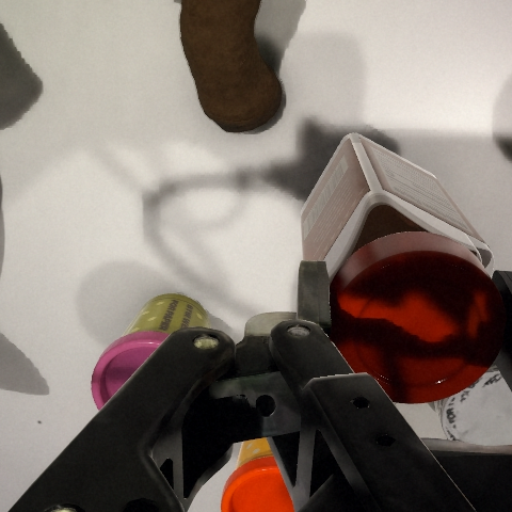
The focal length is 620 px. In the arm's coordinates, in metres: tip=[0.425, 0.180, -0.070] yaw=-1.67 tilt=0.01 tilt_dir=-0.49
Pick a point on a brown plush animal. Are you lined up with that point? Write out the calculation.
Brown plush animal: at (220, 70)
Going straight down, the gripper lands at: (400, 283)
Error right in the image ≈ -0.058 m
Error up in the image ≈ 0.050 m
Image right, in the arm's axes = (cos(yaw), sin(yaw)) = (cos(-1.67), sin(-1.67)) = (-0.099, -0.995)
Image up, in the arm's axes = (-sin(yaw), cos(yaw)) = (0.995, -0.099)
Move = error right · image right + error up · image up = -0.058 · (-0.099, -0.995) + 0.050 · (0.995, -0.099) = (0.055, 0.053) m
New position = tip + move = (0.425, 0.180) + (0.055, 0.053) = (0.480, 0.233) m
Distance to move = √(0.055² + 0.053²) = 0.076 m
Lined up (within 0.02 m)? 0.076 ≥ 0.02, so no
